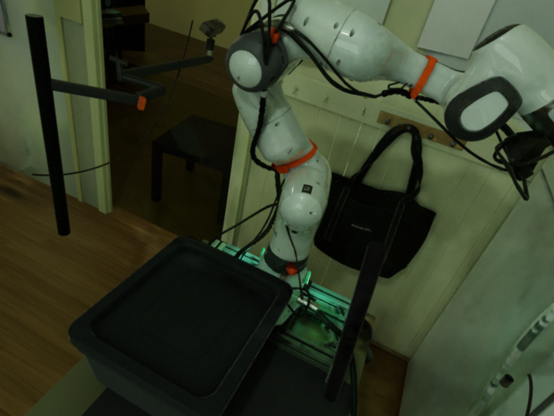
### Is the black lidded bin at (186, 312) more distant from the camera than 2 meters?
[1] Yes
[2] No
[2] No

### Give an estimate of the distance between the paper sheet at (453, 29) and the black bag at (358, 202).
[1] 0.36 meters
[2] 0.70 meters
[2] 0.70 meters

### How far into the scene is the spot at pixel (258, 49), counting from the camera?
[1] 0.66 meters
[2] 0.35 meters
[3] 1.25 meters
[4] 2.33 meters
[1] 0.66 meters

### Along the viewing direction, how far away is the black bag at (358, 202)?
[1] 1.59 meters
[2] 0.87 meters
[1] 1.59 meters

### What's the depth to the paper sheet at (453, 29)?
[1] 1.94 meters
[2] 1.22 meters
[2] 1.22 meters

